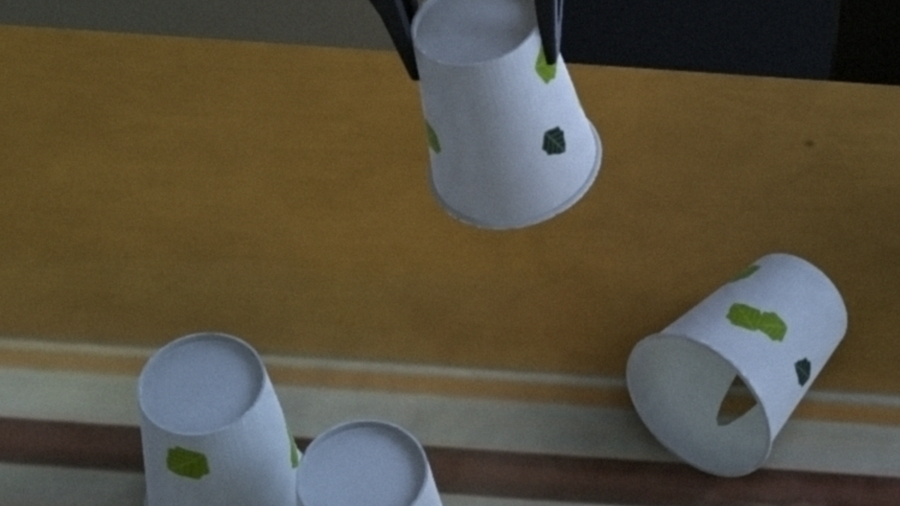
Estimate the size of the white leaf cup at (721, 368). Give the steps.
Physical size ≈ 10.1 cm
Edge pixels: (670, 450), (792, 255)
Size in the image = √((792 - 670)² + (450 - 255)²) = 230 px
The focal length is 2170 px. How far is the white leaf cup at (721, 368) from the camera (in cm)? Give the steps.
Depth = focal length × physical size / size in the image = 2170 × 10.1 / 230 = 95.3 cm
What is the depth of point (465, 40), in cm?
84.6
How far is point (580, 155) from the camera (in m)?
0.882
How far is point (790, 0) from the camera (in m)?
1.871
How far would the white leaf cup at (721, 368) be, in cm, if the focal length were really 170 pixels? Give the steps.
Depth = focal length × physical size / size in the image = 170 × 10.1 / 230 = 7.5 cm
